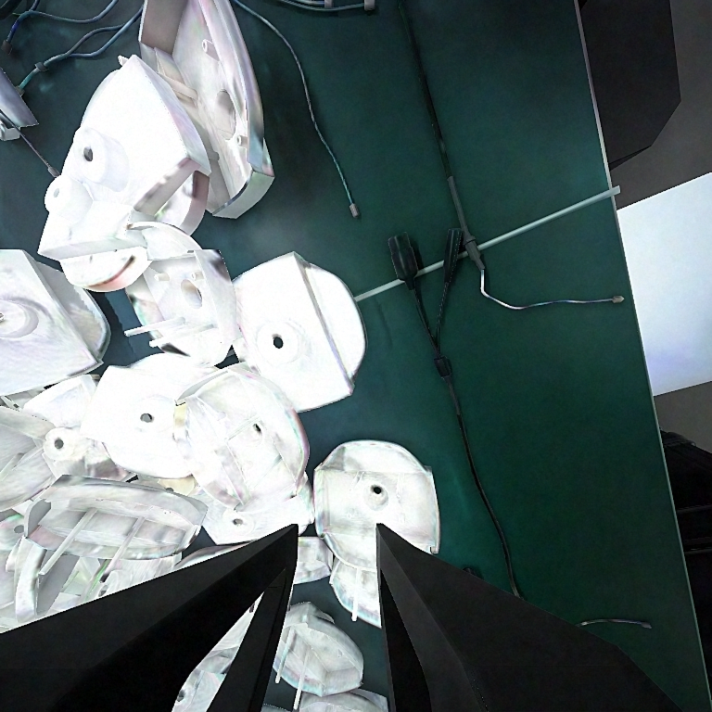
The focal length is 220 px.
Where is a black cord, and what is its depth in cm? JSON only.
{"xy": [403, 271], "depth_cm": 16.4}
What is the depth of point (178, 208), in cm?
15.4
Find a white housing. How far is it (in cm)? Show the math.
Position in the image: (128, 158)
Endpoints: (128, 204), (171, 87)
Apparent span = √((171 - 128)² + (204 - 87)²) = 125 px
Real span ≈ 7.9 cm
Distance from the camera = focal length · real span / apparent span = 220 · 7.9 / 125 = 13.9 cm
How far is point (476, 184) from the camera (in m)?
0.159
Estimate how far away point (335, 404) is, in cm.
21.2
